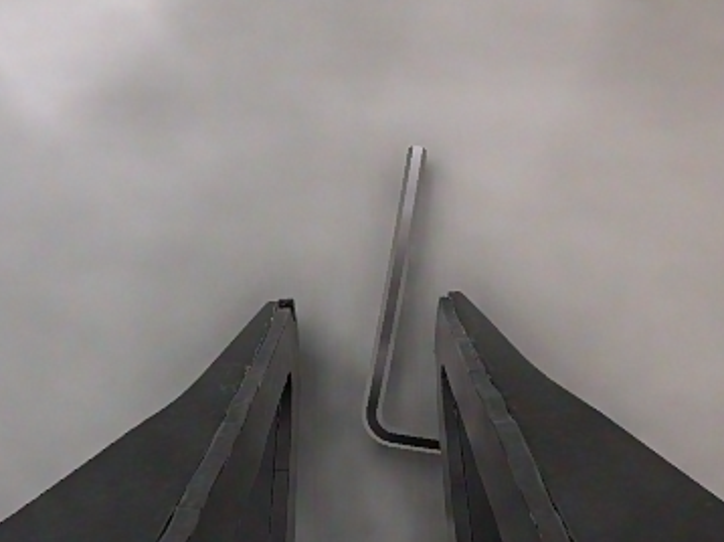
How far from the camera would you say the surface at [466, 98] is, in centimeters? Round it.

approx. 12 centimeters

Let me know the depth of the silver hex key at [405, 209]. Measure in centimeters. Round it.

approx. 11 centimeters

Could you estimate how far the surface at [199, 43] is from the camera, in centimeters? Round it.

approx. 12 centimeters

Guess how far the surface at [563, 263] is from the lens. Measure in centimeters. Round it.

approx. 11 centimeters

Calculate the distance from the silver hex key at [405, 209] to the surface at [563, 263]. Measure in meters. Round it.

approx. 0.04 meters

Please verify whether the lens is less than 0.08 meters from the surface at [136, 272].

no

